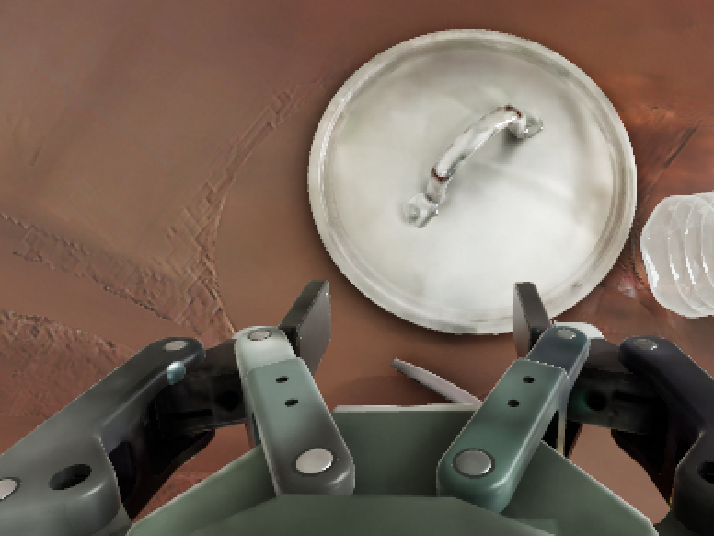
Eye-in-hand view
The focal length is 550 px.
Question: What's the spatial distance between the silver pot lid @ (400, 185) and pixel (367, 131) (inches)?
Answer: The straight-line distance between the silver pot lid @ (400, 185) and pixel (367, 131) is 1.6 in.

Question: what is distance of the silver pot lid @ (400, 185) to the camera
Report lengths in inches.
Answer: From the viewpoint of this photo, the silver pot lid @ (400, 185) is 12.4 in away.

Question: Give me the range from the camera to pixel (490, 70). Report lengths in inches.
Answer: The estimated depth of pixel (490, 70) from the camera is 13.0 in.

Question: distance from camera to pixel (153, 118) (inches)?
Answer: Along the camera's viewing axis, pixel (153, 118) is 14.1 in out.

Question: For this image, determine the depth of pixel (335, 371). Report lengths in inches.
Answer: The estimated depth of pixel (335, 371) from the camera is 12.1 in.

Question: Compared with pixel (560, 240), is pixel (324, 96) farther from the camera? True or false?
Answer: true

